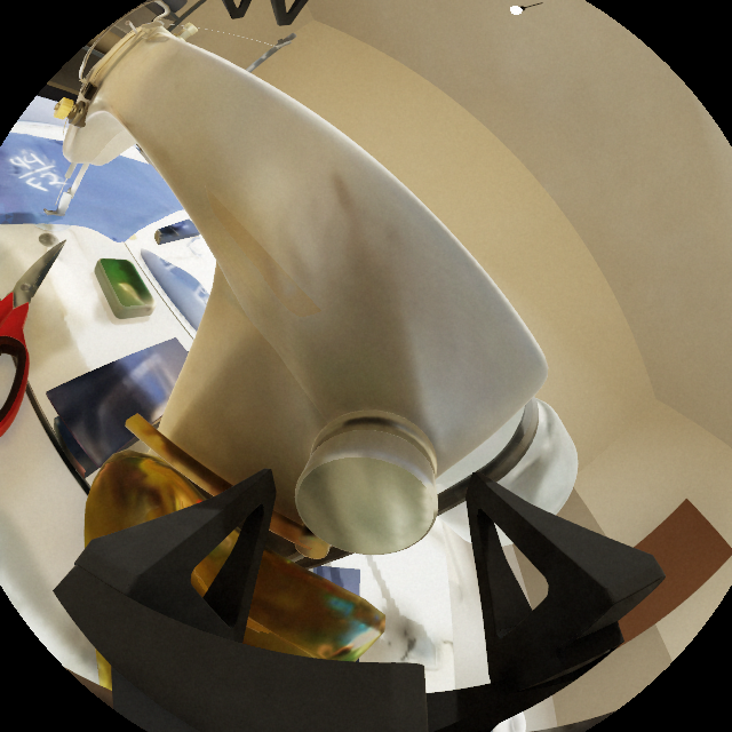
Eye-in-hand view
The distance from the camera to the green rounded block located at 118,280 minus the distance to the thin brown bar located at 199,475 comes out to 8.3 centimeters.
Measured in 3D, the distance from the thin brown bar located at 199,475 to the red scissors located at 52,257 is 25.1 centimeters.
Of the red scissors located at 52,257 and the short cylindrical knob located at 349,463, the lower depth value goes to the short cylindrical knob.
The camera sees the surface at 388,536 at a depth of 9.2 centimeters.
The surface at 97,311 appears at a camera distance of 17.4 centimeters.
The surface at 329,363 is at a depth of 10.9 centimeters.
